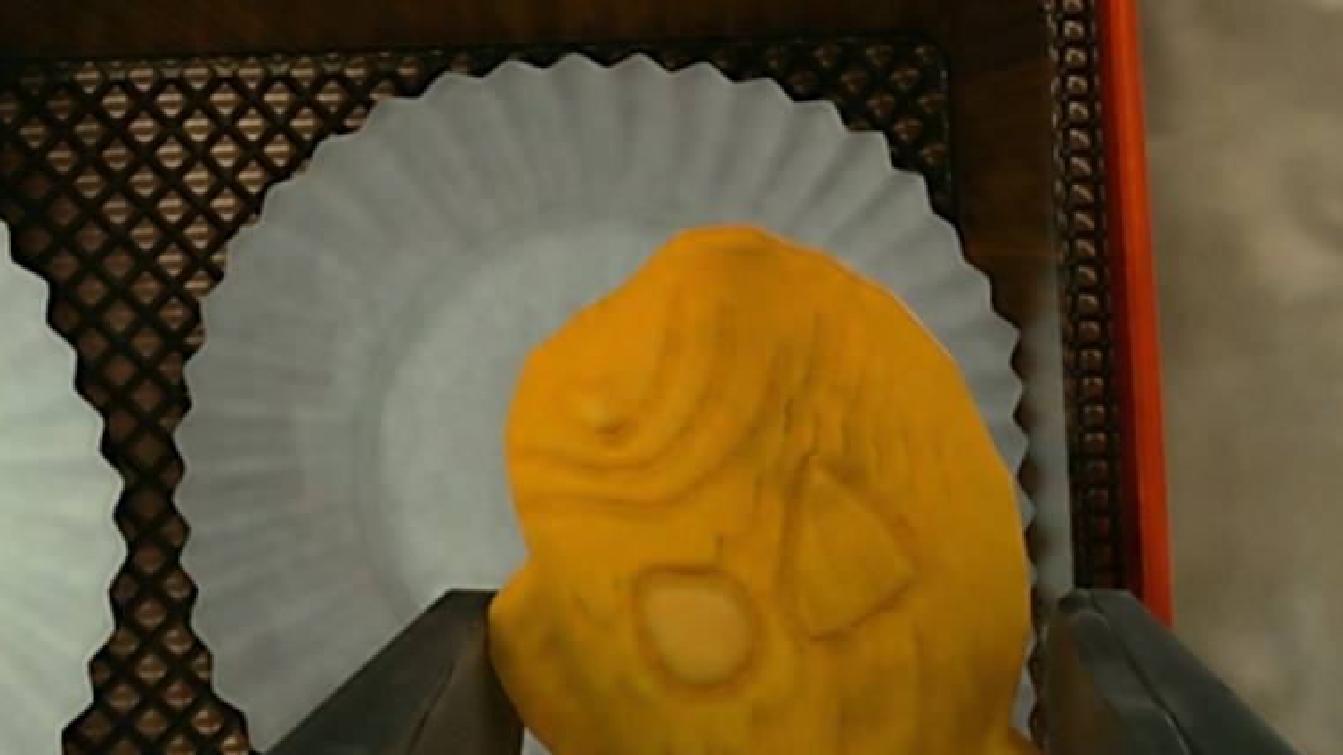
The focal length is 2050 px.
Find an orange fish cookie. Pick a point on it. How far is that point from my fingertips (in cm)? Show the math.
Where the fingertips would meet: pixel (787, 564), depth: about 14.1 cm
Orange fish cookie: pixel (725, 654), depth: about 12.9 cm
Forward = object depth - fingertip depth = 12.9 - 14.1 = -1.2 cm
Right of the fingertips: about -0.4 cm
Down from the fingertips: about 0.3 cm
Distance = sqrt(forward^2 + right^2 + down^2) = sqrt((-1.2)^2 + (-0.4)^2 + 0.3^2) = 1.3 cm
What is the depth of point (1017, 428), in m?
0.198
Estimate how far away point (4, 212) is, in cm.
22.1
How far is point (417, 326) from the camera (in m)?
0.221
